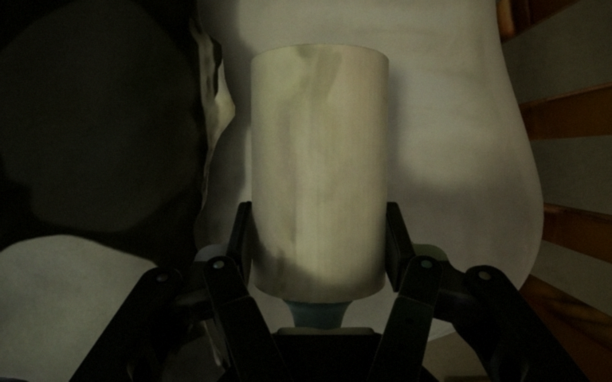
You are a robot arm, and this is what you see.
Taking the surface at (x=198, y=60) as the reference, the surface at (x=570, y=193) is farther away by 85.0 cm.
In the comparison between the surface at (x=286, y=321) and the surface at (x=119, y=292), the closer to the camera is the surface at (x=119, y=292).
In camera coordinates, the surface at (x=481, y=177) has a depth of 28.7 cm.
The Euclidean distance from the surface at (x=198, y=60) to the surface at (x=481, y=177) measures 22.3 cm.
